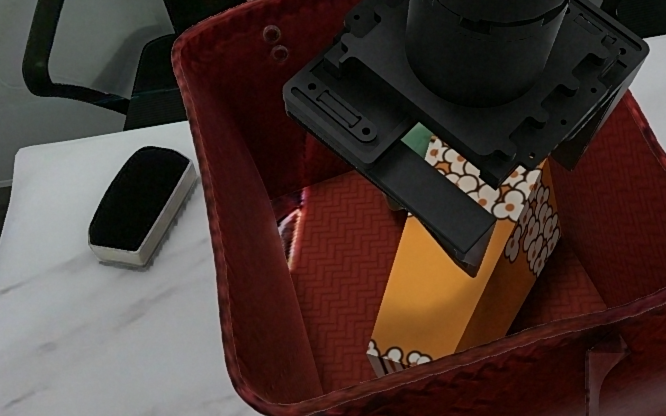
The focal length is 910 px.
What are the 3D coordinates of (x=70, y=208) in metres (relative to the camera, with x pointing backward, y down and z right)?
(-0.836, 0.001, -0.238)

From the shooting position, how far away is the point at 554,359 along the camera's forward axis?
45.0 cm

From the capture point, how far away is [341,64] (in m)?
0.359

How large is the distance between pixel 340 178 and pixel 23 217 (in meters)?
0.297

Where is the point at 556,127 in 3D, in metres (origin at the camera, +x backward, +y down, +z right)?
(-0.352, -0.032, 0.088)

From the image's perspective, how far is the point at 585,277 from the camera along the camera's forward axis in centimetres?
65.0

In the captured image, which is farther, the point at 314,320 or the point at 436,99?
the point at 314,320

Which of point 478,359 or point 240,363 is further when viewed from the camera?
point 240,363

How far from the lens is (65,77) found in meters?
1.775

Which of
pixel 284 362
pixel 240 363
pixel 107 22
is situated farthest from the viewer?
pixel 107 22

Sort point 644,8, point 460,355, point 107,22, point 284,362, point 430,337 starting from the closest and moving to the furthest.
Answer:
point 460,355 → point 284,362 → point 430,337 → point 644,8 → point 107,22

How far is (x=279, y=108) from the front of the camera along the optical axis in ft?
2.387

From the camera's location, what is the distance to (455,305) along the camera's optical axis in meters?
0.576

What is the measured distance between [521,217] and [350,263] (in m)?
0.162

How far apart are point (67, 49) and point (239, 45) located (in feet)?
3.701

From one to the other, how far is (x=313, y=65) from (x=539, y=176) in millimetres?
277

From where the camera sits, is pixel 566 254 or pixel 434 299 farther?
pixel 566 254

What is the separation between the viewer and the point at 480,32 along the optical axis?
306 mm

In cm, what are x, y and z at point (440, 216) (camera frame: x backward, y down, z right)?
(-35.7, 0.3, 4.3)

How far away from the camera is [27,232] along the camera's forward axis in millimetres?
826

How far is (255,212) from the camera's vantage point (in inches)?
25.03

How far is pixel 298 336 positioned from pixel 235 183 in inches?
4.44

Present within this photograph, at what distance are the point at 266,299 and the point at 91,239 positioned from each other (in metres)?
0.271
